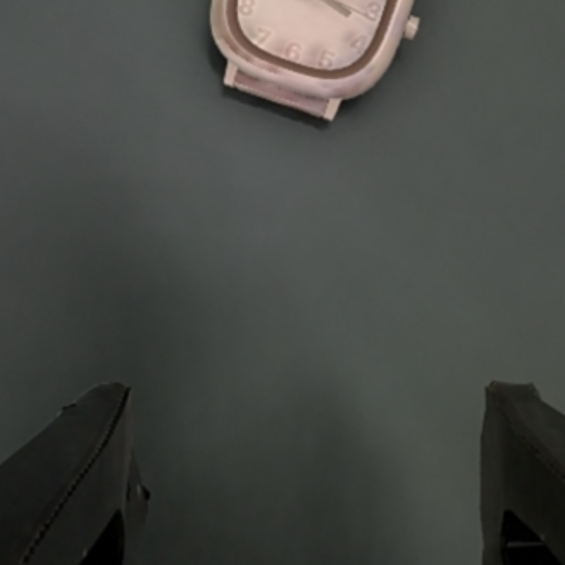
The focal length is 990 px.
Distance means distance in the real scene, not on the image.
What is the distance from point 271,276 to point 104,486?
0.298 feet

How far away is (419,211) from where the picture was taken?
0.590 ft

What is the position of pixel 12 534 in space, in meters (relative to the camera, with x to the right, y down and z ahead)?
(-0.019, 0.018, 0.070)

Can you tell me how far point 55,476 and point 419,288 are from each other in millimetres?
107

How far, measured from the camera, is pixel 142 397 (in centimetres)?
17.4

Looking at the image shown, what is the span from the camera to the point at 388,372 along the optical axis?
176 millimetres

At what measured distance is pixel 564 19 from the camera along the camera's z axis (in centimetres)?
18.5

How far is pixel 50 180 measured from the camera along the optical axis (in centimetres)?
17.9

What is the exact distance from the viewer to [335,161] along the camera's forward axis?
181 millimetres

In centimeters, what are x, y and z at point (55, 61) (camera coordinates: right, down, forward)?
(-4.2, -4.1, 18.2)

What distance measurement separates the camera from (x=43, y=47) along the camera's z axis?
18.2 cm

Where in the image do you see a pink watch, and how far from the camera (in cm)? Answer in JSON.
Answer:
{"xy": [291, 26], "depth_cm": 16.8}

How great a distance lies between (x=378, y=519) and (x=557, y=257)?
2.23 inches

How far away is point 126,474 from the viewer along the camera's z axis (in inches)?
4.02

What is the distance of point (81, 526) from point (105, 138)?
0.109 metres
